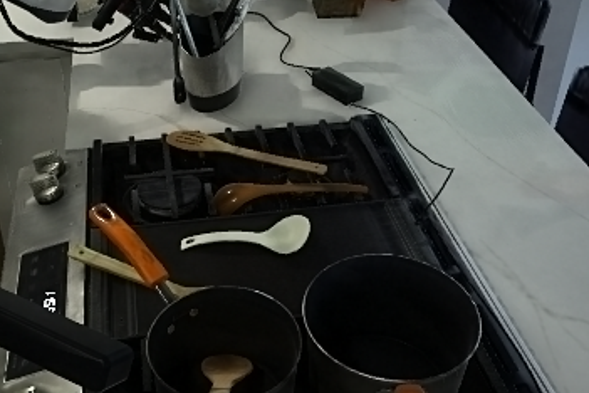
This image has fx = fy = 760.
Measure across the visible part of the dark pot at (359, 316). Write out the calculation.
Real size ≈ 16.1 cm
Edges: (309, 368), (459, 386)
Size in pixels = sqrt((459 - 309)^2 + (386 - 368)^2) = 151 px
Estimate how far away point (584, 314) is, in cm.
103.6
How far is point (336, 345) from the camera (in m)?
0.954
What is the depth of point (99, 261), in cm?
108.9
